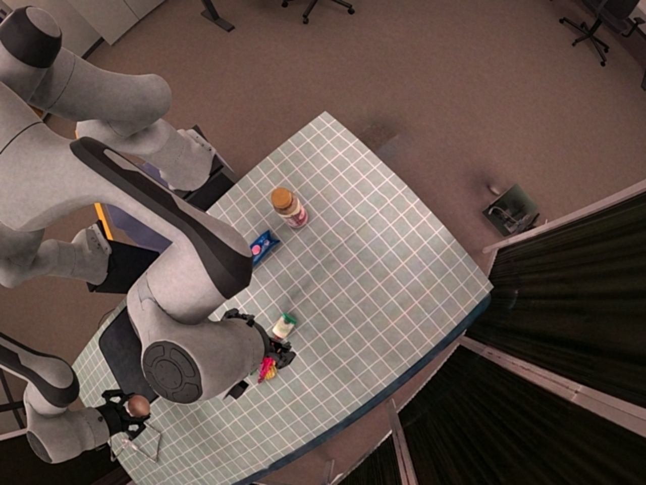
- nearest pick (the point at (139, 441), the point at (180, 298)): point at (180, 298)
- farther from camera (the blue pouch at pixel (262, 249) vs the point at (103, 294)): point at (103, 294)
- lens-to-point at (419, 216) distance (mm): 701
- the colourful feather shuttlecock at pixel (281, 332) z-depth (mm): 658
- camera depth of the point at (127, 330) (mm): 750
